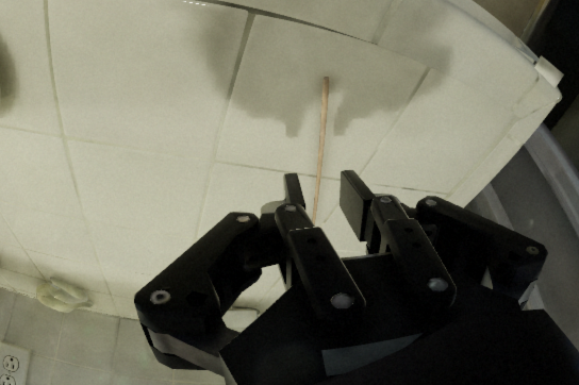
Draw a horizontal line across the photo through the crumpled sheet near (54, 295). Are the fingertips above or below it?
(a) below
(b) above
(b)
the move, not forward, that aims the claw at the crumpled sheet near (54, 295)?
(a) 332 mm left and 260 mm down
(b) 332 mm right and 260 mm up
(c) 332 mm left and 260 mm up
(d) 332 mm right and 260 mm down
(a)
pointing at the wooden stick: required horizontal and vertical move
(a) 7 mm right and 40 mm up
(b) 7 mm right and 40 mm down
(a)
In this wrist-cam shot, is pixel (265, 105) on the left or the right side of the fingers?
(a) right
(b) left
(b)
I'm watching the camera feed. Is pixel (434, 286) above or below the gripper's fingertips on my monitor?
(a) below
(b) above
(a)
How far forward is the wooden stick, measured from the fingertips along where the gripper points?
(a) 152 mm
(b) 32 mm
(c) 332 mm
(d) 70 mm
(b)
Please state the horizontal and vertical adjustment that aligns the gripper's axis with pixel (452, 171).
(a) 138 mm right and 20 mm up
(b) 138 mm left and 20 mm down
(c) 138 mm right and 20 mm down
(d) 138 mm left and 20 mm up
(c)
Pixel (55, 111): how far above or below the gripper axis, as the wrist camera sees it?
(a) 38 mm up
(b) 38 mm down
(a)
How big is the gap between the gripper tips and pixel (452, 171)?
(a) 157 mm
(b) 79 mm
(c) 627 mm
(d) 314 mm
(a)
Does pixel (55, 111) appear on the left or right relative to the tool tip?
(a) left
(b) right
(a)
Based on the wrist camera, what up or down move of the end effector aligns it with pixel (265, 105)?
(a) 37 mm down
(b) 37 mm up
(b)
